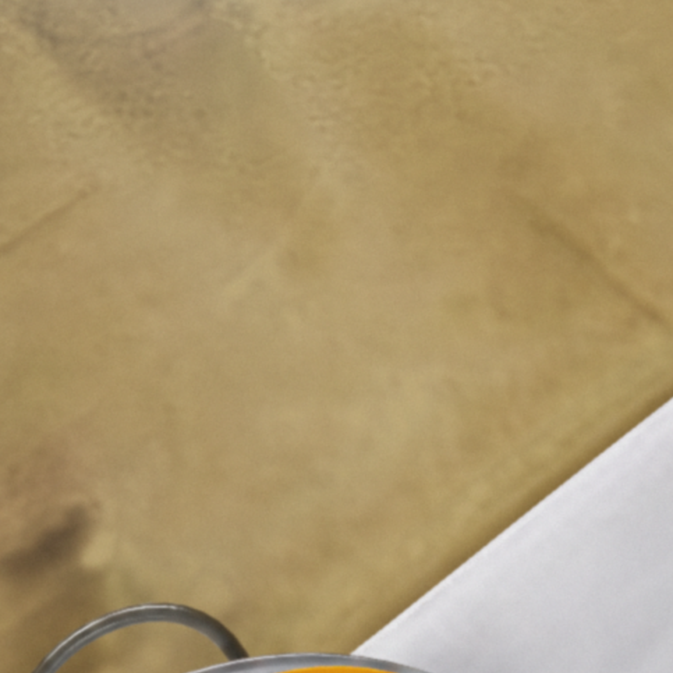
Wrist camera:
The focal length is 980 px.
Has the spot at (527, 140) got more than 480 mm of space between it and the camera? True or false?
False
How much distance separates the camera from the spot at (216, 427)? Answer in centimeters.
~23.2 cm
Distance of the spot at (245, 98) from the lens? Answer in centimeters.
~27.8 cm
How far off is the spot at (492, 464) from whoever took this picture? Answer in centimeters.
~22.6 cm
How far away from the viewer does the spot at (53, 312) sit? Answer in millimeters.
~247 mm
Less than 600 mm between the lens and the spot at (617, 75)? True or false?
True
